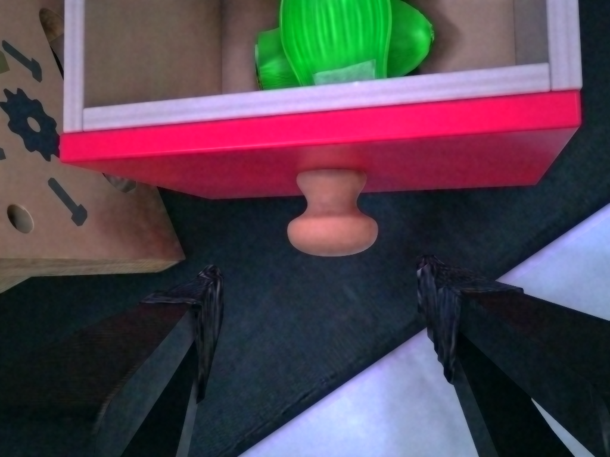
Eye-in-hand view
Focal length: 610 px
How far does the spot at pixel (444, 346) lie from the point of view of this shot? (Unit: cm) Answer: Roughly 13.3 cm.
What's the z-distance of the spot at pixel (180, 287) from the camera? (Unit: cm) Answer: Roughly 13.4 cm.
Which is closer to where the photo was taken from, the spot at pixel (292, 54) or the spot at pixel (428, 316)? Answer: The spot at pixel (428, 316).
